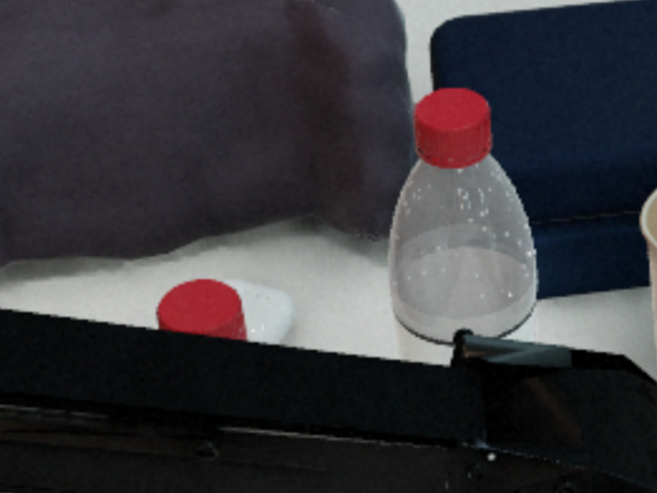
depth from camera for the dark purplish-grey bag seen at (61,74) 95.8 cm
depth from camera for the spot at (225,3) 96.0 cm
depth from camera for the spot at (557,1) 121.1 cm
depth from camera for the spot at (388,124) 94.3 cm
